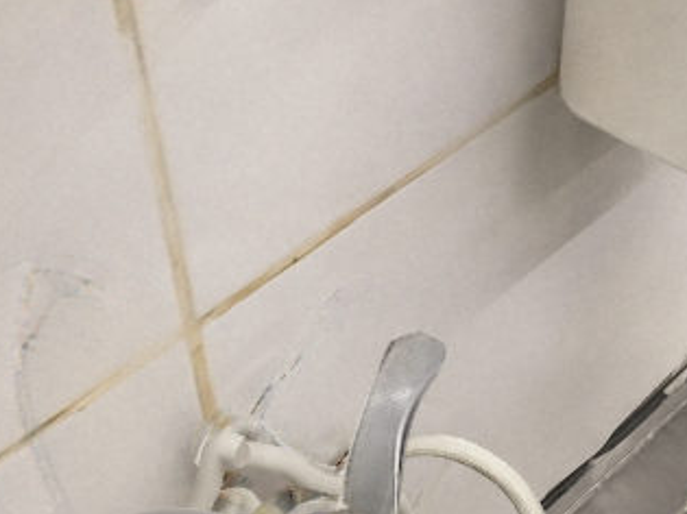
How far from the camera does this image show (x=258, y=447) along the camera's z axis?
0.396 metres

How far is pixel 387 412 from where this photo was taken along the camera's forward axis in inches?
14.26

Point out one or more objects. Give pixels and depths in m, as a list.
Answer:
- tap lever (389, 406): 0.363 m

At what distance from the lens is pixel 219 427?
405mm

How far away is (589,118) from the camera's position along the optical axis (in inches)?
18.16

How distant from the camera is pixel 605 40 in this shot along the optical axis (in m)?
0.436

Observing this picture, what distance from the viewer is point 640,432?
0.701 metres

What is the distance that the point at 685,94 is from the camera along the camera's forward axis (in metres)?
0.422

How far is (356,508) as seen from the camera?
347mm
